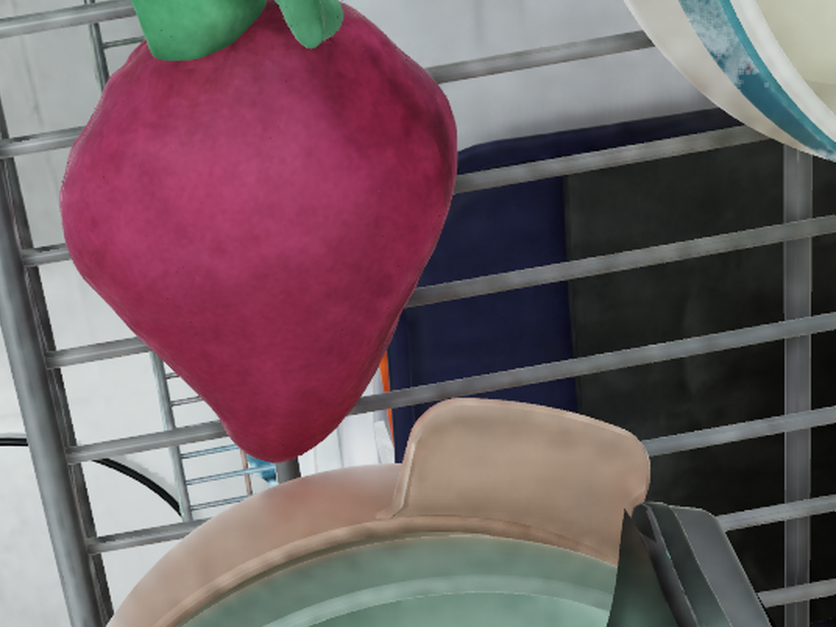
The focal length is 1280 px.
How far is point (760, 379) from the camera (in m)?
0.654
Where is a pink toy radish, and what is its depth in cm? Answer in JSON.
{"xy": [248, 216], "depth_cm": 18.6}
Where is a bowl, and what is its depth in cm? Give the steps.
Position in the image: (448, 464)
Opposite edges: (143, 576), (646, 454)
Apparent size = √((646 − 143)² + (576 − 454)²) = 518 px
Actual size ≈ 8.3 cm
Distance = focal length × actual size / apparent size = 1280 × 8.3 / 518 = 20.5 cm
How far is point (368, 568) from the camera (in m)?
0.178
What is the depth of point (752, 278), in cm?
63.4
